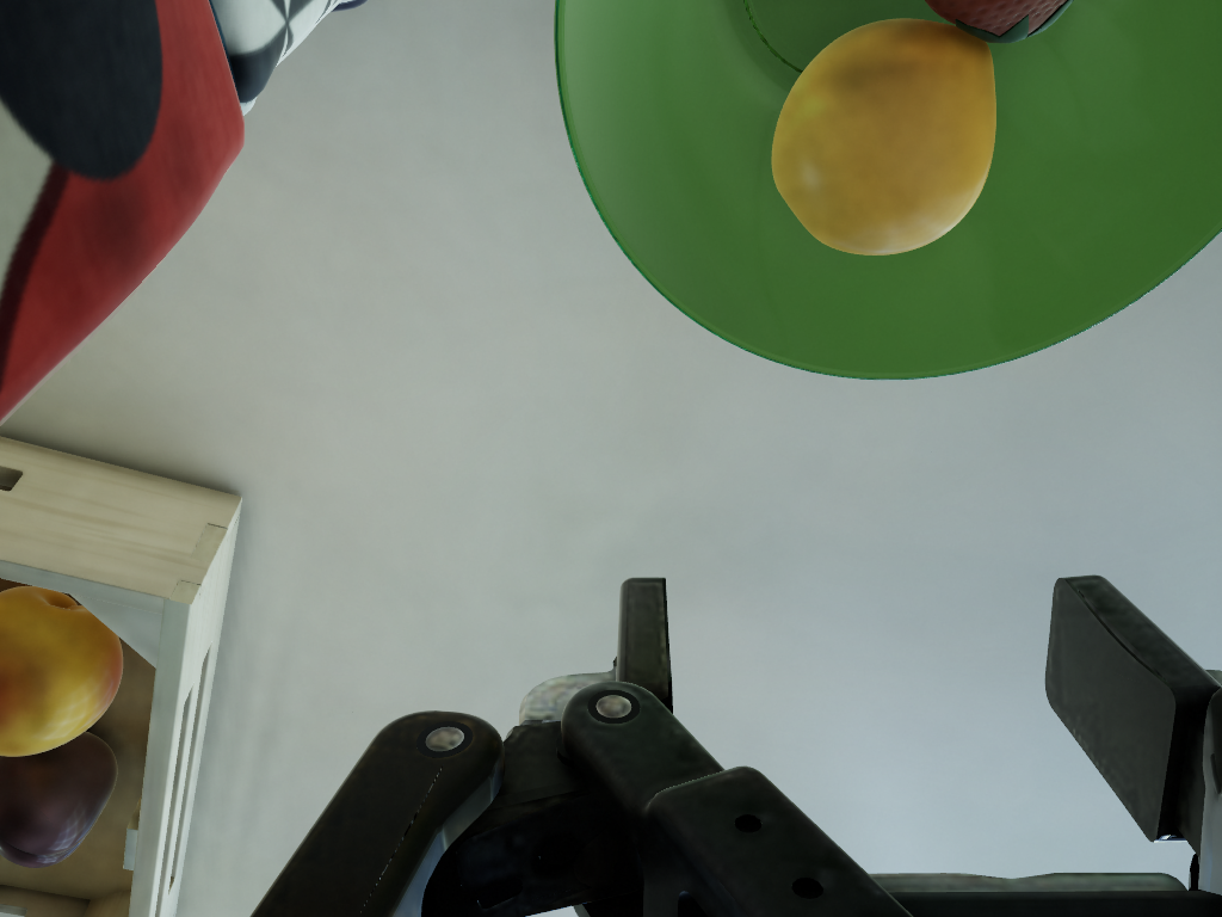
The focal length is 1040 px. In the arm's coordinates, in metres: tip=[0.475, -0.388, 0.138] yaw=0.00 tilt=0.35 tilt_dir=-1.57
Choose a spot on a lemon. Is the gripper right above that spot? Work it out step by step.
Lemon: pixel (872, 114)
Spot straight below the gripper: (773, 291)
Offset right in the image ≈ 0.022 m
Offset up in the image ≈ 0.040 m
Image right, in the arm's axes = (cos(yaw), sin(yaw)) = (cos(0.00), sin(0.00)) = (1.000, 0.000)
Image up, in the arm's axes = (-sin(yaw), cos(yaw)) = (0.000, 1.000)
Move = offset right · image right + offset up · image up = 0.022 · (1.000, 0.000) + 0.040 · (0.000, 1.000) = (0.022, 0.040) m
New position = tip + move = (0.475, -0.388) + (0.022, 0.040) = (0.497, -0.348) m
Length of the move = √(0.022² + 0.040²) = 0.046 m
Lined up (within 0.02 m)? 0.046 ≥ 0.02, so no
